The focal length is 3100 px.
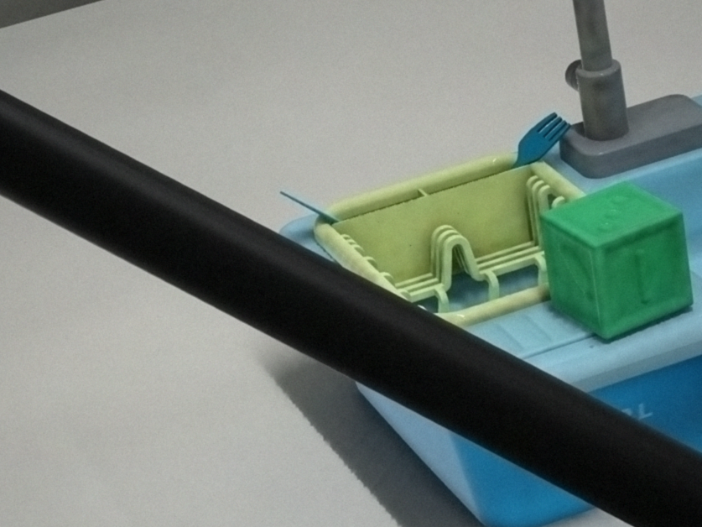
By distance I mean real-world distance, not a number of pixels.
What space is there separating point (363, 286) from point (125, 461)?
103.5 cm

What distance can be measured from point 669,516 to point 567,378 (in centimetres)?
86.0

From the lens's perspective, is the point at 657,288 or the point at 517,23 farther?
the point at 517,23

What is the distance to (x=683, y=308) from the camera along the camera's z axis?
1.585 meters

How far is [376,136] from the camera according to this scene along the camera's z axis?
6.899 ft

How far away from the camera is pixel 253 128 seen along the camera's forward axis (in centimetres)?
214.8

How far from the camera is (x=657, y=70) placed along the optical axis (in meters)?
2.129

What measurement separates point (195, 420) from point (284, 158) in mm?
360

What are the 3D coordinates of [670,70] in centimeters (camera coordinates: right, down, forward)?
(21.9, -13.2, 212.4)

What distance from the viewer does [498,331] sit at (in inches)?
62.96

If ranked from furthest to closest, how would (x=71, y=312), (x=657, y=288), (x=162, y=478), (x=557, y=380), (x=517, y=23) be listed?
(x=517, y=23)
(x=71, y=312)
(x=162, y=478)
(x=657, y=288)
(x=557, y=380)

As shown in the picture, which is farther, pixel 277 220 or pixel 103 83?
pixel 103 83

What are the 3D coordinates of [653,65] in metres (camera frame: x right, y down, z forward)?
(0.209, -0.137, 2.138)

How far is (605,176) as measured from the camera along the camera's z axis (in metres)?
1.752

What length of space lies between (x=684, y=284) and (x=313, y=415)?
0.272m

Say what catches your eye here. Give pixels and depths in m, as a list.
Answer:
- blue toy fork (535, 142): 1.771 m
- grey toy faucet (636, 128): 1.769 m
- green block (593, 248): 1.547 m

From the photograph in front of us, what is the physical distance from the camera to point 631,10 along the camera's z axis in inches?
87.99

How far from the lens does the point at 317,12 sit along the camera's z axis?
2331mm
